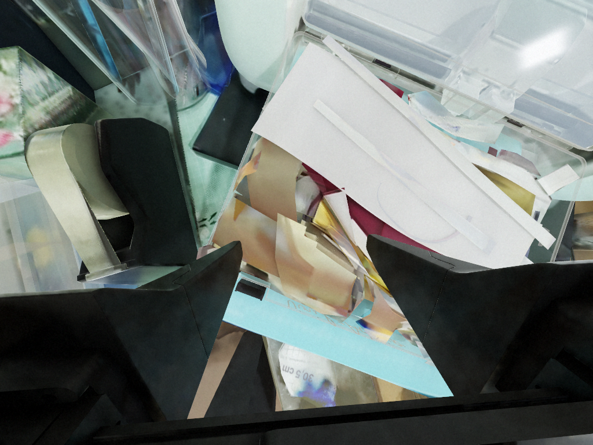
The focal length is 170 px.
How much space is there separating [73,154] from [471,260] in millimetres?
368

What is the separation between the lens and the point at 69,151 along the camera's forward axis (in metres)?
0.138

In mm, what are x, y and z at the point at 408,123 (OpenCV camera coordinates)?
(111, -98, 172)

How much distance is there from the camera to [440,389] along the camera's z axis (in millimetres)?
198

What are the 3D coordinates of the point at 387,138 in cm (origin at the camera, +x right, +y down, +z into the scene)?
(8.9, -8.2, 17.1)

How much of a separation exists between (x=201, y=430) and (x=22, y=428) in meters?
0.030

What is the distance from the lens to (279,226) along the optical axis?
16.6cm

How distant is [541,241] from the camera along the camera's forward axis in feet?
0.576

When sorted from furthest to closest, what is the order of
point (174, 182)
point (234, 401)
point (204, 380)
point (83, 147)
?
point (204, 380) → point (234, 401) → point (174, 182) → point (83, 147)

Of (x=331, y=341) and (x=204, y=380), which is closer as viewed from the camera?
(x=331, y=341)

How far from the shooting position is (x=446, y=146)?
0.561 ft

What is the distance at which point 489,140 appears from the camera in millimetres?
184

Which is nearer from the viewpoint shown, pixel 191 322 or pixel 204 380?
pixel 191 322

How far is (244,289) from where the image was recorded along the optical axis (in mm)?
166

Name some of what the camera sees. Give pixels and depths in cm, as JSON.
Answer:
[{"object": "long white paper strip", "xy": [497, 195], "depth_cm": 17.3}, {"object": "clear container", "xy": [79, 27], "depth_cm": 16.4}, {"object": "black tape dispenser", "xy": [100, 196], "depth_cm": 15.3}, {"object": "large white paper sheet", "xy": [299, 123], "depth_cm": 16.6}]

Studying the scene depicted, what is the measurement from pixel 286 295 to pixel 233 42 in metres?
0.283

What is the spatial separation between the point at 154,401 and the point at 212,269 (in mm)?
39

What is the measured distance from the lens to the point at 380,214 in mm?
169
